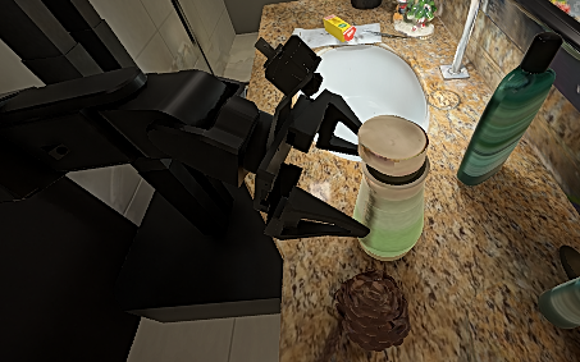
The z-distance from the camera to the pale green bottle near (x=389, y=234) is 240 mm.
When the dark green bottle near (x=515, y=118) and the small bottle near (x=578, y=306) are compared by distance to the camera, the closer is the small bottle.
Judging by eye, the steel faucet near (x=456, y=67) is 460 mm from the camera.
A string stretched from the point at (x=138, y=246) to the pale green bottle near (x=389, y=234) would measure 1022 mm.
Seen from the camera, of the point at (x=225, y=147) and the point at (x=197, y=234) the further one is the point at (x=197, y=234).
Between the point at (x=138, y=246) and the point at (x=329, y=35), the one lying at greater depth is the point at (x=138, y=246).
Of the point at (x=178, y=173) and the point at (x=361, y=288), the camera is farther from the point at (x=178, y=173).
